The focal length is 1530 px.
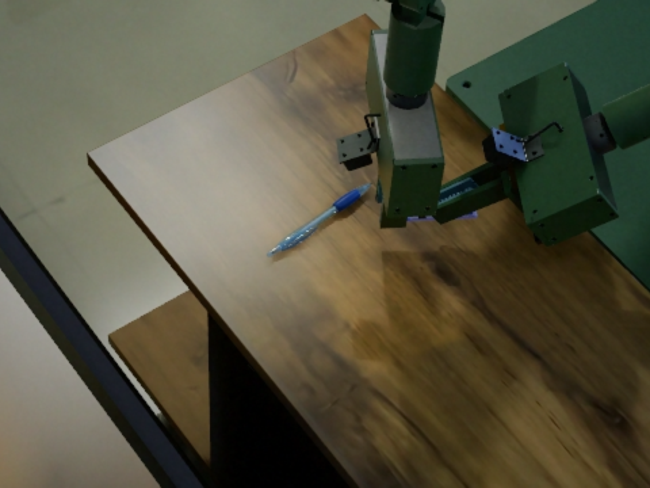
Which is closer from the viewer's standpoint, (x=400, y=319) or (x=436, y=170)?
(x=436, y=170)

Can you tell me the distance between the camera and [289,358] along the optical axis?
4.486ft

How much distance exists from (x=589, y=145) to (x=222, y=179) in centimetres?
36.1

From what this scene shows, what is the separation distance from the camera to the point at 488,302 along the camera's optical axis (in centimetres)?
141.4

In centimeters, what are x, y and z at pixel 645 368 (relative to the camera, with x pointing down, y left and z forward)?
(11.1, -28.8, 138.1)

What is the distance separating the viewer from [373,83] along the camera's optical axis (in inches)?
52.66

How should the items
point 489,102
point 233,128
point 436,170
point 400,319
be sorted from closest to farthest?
point 436,170 < point 400,319 < point 233,128 < point 489,102

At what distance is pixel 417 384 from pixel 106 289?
2.265 feet

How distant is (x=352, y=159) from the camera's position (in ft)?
4.37

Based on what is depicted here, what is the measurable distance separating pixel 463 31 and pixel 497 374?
0.98 m

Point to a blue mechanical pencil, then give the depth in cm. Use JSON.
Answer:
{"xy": [285, 241], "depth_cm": 143.1}

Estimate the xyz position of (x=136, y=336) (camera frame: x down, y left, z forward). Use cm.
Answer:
(10.7, 21.7, 175.8)

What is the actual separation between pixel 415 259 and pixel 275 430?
0.21 metres

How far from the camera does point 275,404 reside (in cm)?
137.6

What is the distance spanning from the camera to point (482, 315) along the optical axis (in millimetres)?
1406

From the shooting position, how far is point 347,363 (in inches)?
53.82

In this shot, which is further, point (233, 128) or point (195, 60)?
point (195, 60)

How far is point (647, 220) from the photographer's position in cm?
174.1
